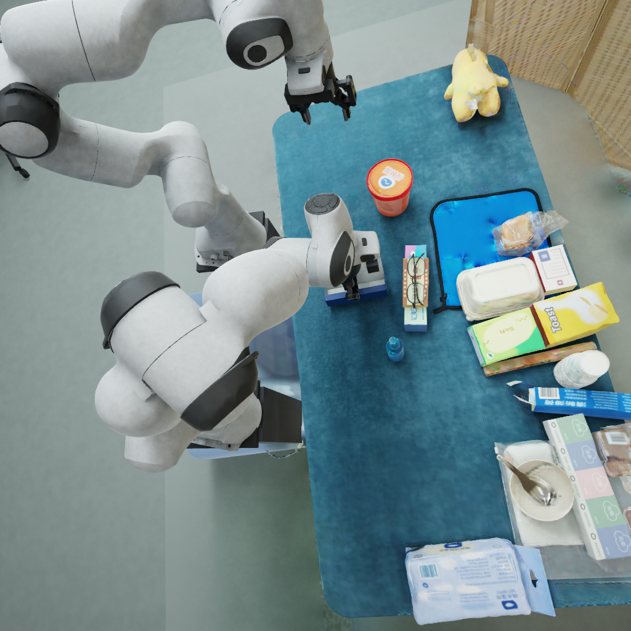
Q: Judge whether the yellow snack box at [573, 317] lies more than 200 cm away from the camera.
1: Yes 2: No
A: 2
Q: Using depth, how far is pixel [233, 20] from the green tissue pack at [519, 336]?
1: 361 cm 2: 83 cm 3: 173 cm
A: 2
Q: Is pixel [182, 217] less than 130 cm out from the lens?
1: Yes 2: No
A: 1
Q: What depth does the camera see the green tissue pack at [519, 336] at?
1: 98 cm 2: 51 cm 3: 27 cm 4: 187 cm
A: 1
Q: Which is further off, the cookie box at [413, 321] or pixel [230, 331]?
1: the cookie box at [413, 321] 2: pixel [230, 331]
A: 1
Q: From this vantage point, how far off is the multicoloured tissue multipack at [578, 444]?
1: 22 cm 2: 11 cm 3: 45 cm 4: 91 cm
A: 4
